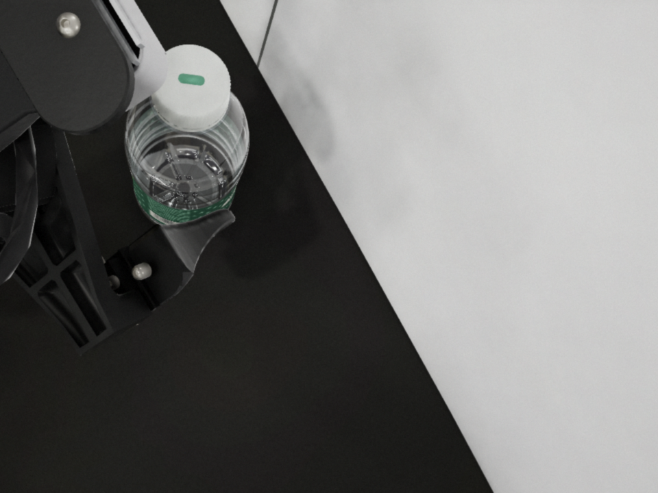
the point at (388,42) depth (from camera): 28.1 centimetres.
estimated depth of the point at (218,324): 41.3 centimetres.
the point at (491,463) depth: 41.8 centimetres.
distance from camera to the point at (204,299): 41.3 centimetres.
